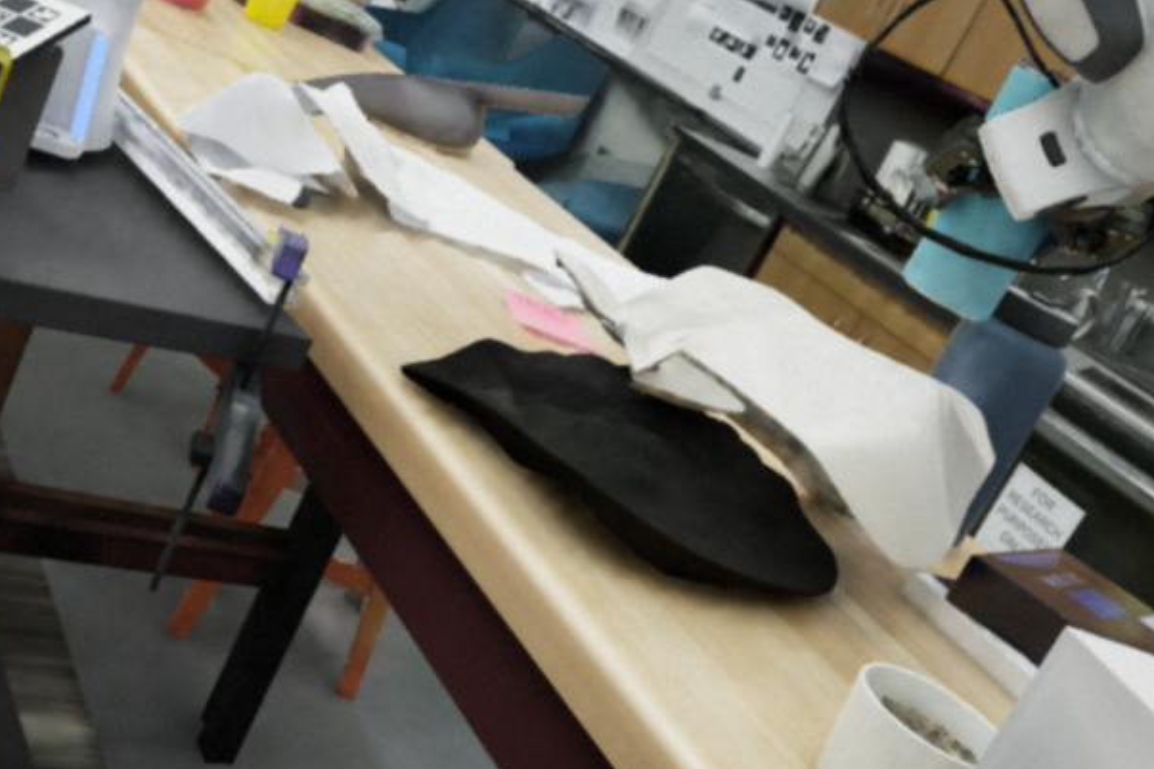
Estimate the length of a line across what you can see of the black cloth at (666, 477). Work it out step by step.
Physical size ≈ 26.8 cm
Edge pixels: (485, 338), (820, 595)
Apparent size = √((820 - 485)² + (595 - 338)²) = 422 px
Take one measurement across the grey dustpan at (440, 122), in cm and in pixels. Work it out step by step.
Physical size ≈ 8.2 cm
Edge pixels: (437, 147), (446, 80)
Apparent size = √((446 - 437)² + (147 - 80)²) = 68 px
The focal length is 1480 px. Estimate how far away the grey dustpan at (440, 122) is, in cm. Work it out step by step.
Distance from the camera = focal length × physical size / apparent size = 1480 × 8.2 / 68 = 178.5 cm
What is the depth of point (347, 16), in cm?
226.7
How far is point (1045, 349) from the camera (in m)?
1.143
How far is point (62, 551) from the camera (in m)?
1.936
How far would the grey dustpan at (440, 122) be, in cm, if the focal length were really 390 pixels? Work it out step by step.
Distance from the camera = focal length × physical size / apparent size = 390 × 8.2 / 68 = 47.0 cm
